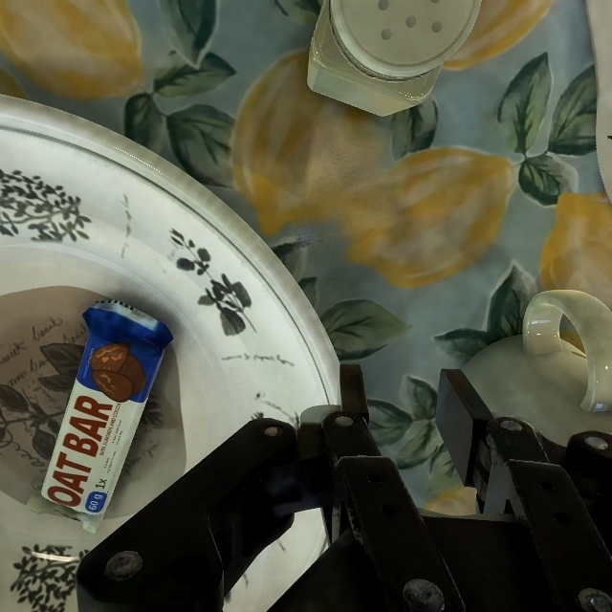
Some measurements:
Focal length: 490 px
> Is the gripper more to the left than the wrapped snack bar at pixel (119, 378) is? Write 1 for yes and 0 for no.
0
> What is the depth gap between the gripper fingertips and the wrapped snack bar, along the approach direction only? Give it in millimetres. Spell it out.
Sixty-eight millimetres
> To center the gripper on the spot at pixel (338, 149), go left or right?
Left
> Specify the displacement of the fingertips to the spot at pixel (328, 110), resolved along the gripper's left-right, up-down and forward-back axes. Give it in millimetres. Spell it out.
Twenty-three millimetres left; one hundred millimetres up; ninety-three millimetres forward
